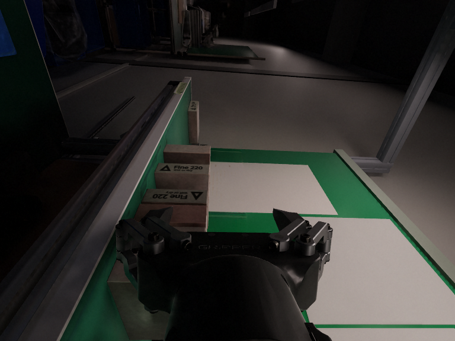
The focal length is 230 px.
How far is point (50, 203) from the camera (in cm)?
51.9
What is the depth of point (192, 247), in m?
0.114
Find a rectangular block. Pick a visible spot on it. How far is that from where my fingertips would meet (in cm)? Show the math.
Where the fingertips would meet: pixel (222, 206), depth ≈ 23.2 cm
Rectangular block: pixel (195, 108), depth ≈ 60.4 cm
Ahead = object depth − fingertip depth = 60.4 − 23.2 = 37.2 cm
Right of the fingertips ≈ -8.1 cm
Down from the fingertips ≈ -20.2 cm
Straight-line distance = √(ahead² + right² + down²) = √(37.2² + (-8.1)² + (-20.2)²) = 43.1 cm
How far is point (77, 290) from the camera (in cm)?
13.1
